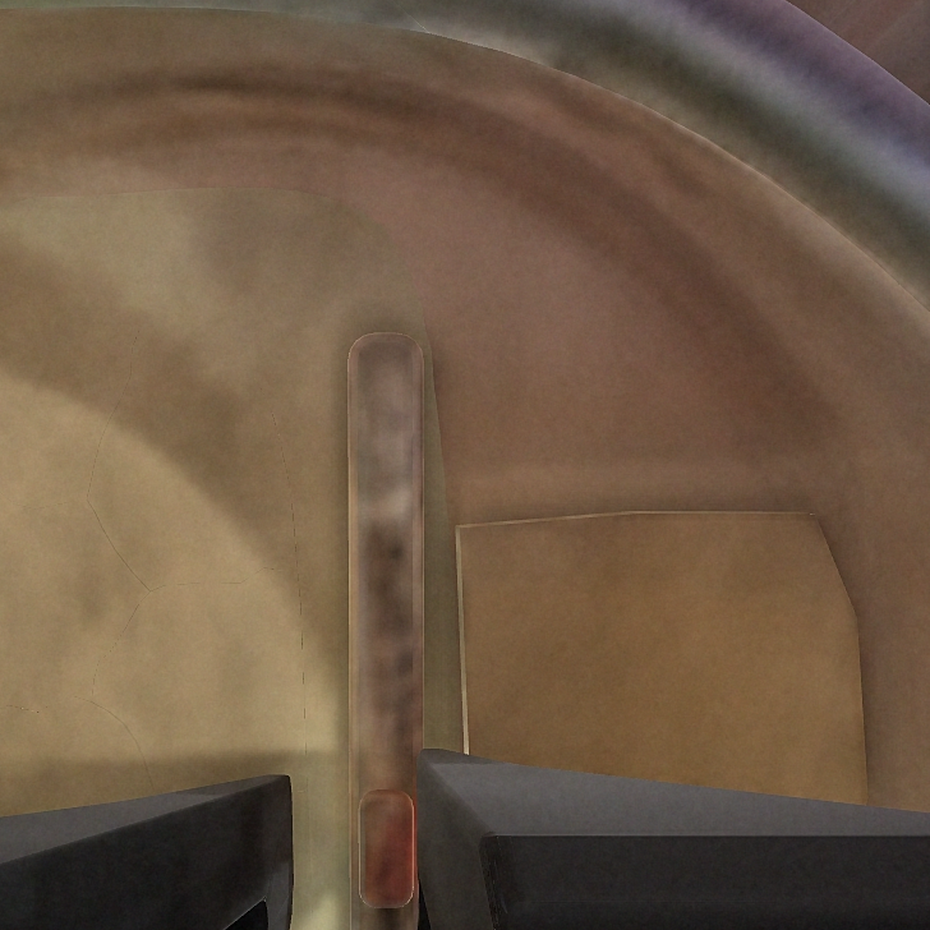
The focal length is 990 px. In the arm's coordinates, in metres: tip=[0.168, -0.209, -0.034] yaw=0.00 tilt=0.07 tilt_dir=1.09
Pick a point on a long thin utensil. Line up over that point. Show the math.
Long thin utensil: at (388, 750)
Going straight down, the gripper lands at: (359, 797)
Error right in the picture: about 0.003 m
Error up in the picture: about 0.005 m
Picture right, in the arm's axes = (cos(yaw), sin(yaw)) = (cos(0.00), sin(0.00)) = (1.000, 0.000)
Picture up, in the arm's axes = (-sin(yaw), cos(yaw)) = (0.000, 1.000)
Move = error right * picture right + error up * picture up = 0.003 * (1.000, 0.000) + 0.005 * (0.000, 1.000) = (0.003, 0.005) m
Target = tip + move = (0.168, -0.209) + (0.003, 0.005) = (0.171, -0.204) m
Distance to move = sqrt(0.003^2 + 0.005^2) = 0.006 m
Lined up before moving (within 0.02 m)? 0.006 < 0.02, so yes
